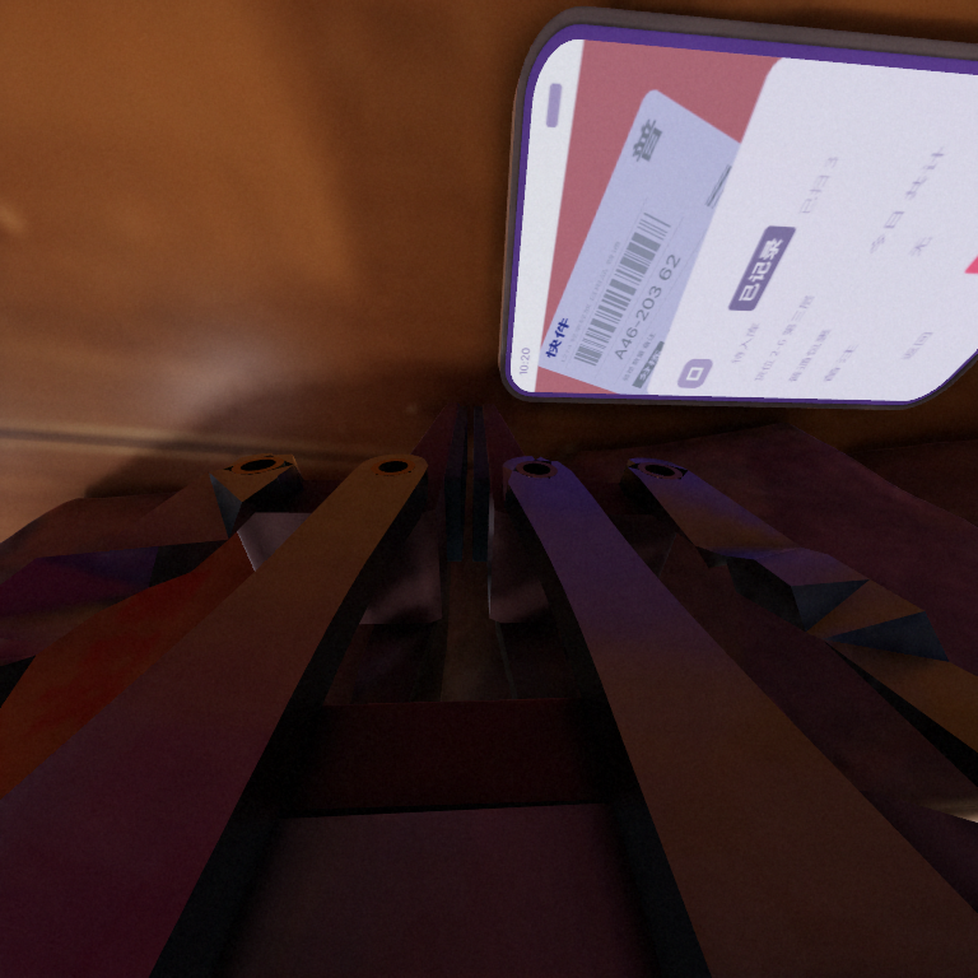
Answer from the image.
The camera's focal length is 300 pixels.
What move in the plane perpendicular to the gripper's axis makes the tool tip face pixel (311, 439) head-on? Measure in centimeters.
6.7 cm left and 0.7 cm down in the gripper frame.
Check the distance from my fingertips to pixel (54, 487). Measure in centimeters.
It's 19.2 cm.
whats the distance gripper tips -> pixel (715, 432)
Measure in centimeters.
It's 10.7 cm.
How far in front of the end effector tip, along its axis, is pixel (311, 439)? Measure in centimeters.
1.8 cm or so.
